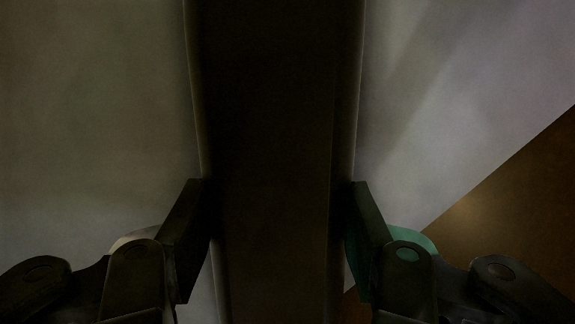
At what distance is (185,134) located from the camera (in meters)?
0.125

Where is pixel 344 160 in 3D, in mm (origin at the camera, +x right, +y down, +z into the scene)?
(18, 0, 106)

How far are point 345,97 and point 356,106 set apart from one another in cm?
1.0

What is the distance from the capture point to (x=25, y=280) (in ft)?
0.231

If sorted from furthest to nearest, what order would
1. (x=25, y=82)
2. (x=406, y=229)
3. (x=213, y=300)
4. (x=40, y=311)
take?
1. (x=213, y=300)
2. (x=25, y=82)
3. (x=406, y=229)
4. (x=40, y=311)

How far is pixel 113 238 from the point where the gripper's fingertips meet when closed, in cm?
7.6

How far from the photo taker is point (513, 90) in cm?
11.8

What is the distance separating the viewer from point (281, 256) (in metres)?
0.116

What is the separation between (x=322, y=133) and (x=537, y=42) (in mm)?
81

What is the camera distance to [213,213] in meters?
0.111

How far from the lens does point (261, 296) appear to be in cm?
12.3

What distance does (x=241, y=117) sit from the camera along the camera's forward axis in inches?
3.76

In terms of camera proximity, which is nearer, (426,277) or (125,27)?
(426,277)

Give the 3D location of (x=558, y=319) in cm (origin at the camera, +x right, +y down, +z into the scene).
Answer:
(5.0, 2.9, 6.2)

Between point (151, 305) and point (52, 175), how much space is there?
0.097 m

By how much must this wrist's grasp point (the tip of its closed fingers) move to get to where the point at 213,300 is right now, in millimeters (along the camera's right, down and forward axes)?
(-31, 51, 32)

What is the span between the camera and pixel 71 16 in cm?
10.8

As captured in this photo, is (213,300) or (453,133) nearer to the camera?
(453,133)

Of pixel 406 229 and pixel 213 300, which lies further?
pixel 213 300

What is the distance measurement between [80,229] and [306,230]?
99 mm

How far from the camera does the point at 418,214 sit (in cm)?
13.8

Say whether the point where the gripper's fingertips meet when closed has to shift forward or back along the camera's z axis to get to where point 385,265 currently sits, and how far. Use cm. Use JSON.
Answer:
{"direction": "back", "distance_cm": 5.2}

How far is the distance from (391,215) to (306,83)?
74 millimetres

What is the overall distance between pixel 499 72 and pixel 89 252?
17.7cm

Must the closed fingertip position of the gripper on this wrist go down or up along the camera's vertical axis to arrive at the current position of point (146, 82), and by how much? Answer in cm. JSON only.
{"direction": "up", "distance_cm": 4.1}

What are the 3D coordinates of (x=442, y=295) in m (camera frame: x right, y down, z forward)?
(0.034, 0.030, 0.074)

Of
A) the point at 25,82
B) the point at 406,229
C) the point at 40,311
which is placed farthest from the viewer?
the point at 25,82
